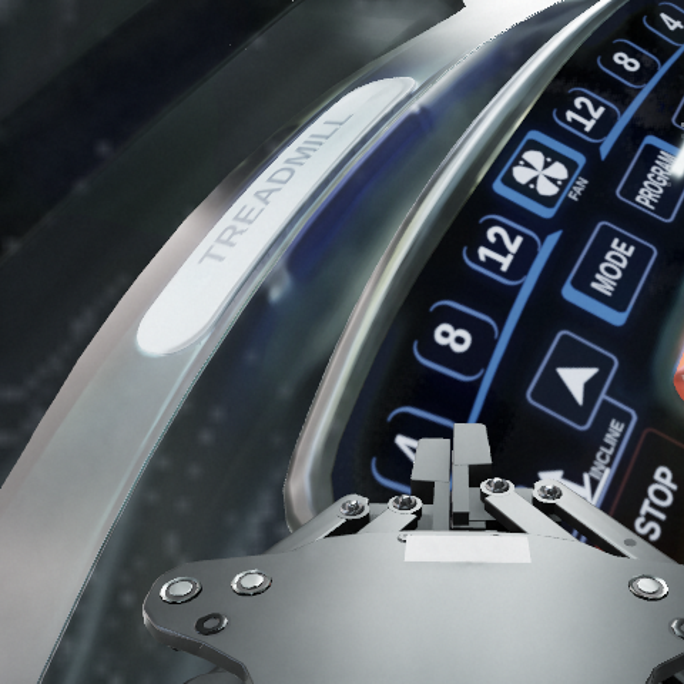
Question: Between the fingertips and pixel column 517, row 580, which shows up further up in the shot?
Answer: the fingertips

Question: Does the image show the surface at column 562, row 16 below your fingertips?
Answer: no

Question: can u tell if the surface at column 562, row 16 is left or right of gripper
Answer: right

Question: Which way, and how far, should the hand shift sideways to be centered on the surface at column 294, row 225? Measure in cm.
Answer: left 6.8

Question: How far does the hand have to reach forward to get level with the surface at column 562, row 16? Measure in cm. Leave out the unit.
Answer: 33.8

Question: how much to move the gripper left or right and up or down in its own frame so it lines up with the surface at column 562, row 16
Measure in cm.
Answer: right 6.3, up 10.8

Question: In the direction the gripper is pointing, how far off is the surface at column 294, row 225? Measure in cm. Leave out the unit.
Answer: 16.9

